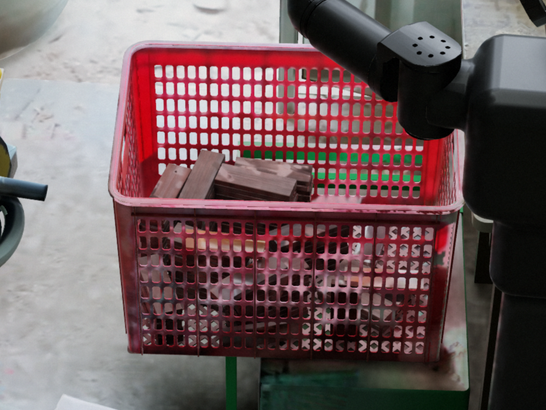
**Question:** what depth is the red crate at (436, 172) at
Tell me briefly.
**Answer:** About 4.03 m.

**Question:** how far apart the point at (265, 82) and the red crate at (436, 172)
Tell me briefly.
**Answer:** Around 0.39 m, point to point.

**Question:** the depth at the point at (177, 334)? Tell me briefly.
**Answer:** Depth: 3.79 m.

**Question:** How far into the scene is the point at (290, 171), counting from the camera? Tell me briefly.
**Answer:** 4.00 m from the camera.

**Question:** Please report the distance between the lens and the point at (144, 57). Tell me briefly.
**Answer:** Around 3.87 m.

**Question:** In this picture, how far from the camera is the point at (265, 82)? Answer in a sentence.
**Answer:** The depth is 3.90 m.

